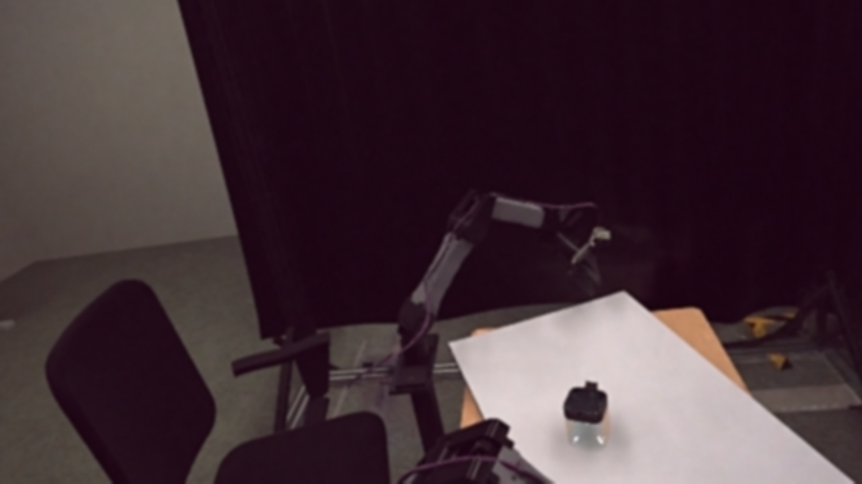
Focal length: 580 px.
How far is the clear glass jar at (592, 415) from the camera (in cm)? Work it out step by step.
Real span ≈ 8.2 cm
Edges: (565, 418), (608, 414)
Span in the image = √((608 − 565)² + (418 − 414)²) = 43 px
Distance from the camera = focal length × real span ÷ span in the image = 580 × 8.2 ÷ 43 = 110.6 cm
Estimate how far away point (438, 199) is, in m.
2.78
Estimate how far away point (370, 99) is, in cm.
268.7
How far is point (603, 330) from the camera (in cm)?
145.9
